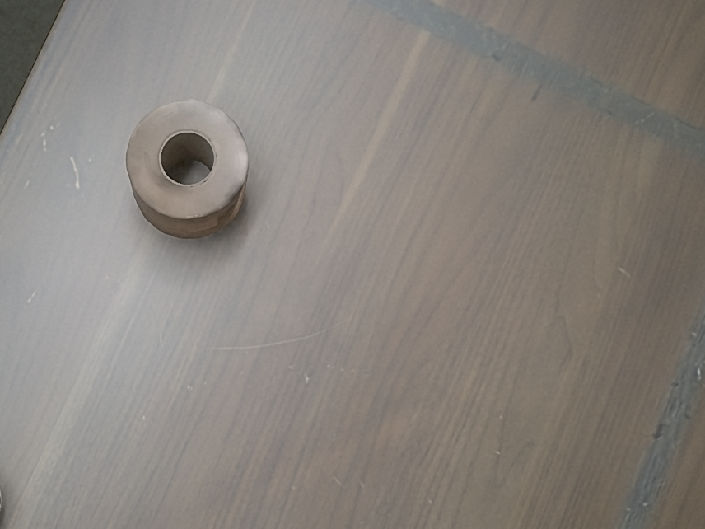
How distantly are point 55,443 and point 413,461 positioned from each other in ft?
0.73

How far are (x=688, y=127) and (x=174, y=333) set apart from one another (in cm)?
36.0

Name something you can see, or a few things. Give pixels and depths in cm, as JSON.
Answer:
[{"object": "tan roll", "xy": [206, 127], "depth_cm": 93.7}]

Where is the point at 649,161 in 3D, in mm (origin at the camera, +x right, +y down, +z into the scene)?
(193, -67, 1047)

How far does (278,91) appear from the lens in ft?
3.38

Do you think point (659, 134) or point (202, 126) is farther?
point (659, 134)

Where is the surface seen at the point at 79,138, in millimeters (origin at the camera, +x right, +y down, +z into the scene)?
(-173, -80, 1016)

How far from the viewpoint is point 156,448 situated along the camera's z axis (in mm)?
996

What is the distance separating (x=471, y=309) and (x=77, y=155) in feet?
0.88

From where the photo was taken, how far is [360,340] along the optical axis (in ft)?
3.33

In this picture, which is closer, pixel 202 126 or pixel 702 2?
pixel 202 126

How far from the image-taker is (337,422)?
39.68 inches

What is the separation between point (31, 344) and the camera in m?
1.00

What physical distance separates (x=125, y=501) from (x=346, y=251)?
0.21 m

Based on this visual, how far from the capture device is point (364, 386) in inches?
39.85

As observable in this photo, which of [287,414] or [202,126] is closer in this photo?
[202,126]

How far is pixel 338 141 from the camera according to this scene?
1030 millimetres

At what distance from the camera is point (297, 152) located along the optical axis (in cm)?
102.7
